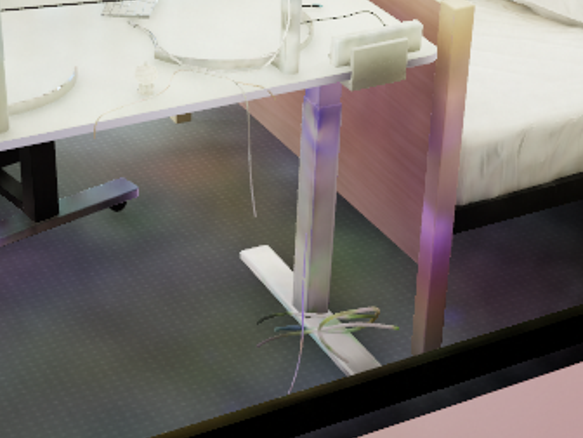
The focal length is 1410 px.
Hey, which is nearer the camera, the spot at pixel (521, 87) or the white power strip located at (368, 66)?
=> the white power strip located at (368, 66)
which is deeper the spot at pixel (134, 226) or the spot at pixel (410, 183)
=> the spot at pixel (134, 226)
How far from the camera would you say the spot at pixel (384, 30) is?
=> 10.1 ft
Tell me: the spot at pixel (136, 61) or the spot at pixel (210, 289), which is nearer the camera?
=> the spot at pixel (136, 61)
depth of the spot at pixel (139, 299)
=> 12.9 ft
